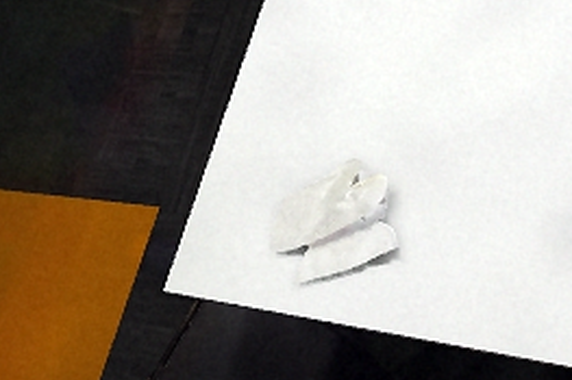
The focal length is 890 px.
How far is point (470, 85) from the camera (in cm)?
108.4
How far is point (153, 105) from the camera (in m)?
2.323
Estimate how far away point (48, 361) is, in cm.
214.6
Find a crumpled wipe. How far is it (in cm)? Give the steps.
Position in the image: (327, 218)
Edges: (276, 251), (386, 196)
Size in pixels = sqrt((386 - 276)**2 + (251 - 196)**2) = 123 px
True size ~ 15.7 cm
Distance = focal length * true size / size in pixels = 890 * 15.7 / 123 = 113.6 cm
